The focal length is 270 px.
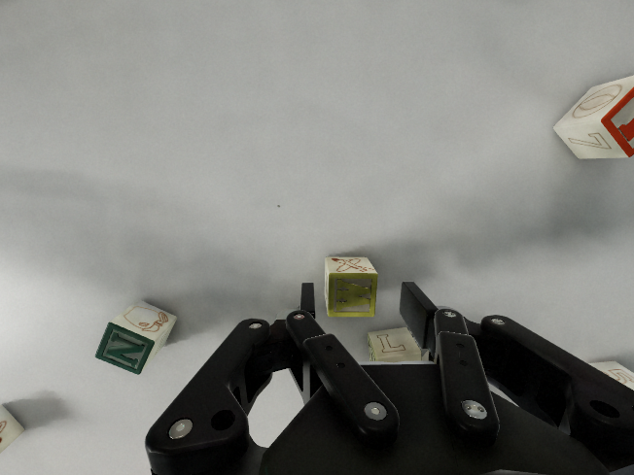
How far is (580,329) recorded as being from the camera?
0.210 meters

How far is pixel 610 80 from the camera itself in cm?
16.7

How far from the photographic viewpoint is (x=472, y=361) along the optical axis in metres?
0.084

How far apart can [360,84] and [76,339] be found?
0.265 m

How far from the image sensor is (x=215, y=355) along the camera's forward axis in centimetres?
9.4

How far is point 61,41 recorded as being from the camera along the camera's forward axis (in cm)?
15.7

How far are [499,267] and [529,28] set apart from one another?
14.5 centimetres

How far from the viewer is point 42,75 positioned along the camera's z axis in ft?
0.526

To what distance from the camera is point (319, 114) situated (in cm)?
16.8

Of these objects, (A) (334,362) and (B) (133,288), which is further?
(B) (133,288)

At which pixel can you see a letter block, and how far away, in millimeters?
[346, 288], 164 millimeters

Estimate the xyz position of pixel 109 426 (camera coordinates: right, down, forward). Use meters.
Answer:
(-0.173, 0.159, 0.223)

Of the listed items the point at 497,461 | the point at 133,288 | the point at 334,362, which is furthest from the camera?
the point at 133,288

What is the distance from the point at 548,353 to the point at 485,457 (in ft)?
0.181

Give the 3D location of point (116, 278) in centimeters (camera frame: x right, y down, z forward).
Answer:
(-13.9, 2.9, 19.1)

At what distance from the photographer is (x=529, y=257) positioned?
0.636 ft

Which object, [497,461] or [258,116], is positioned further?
[258,116]

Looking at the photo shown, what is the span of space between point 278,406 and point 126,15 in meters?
0.278
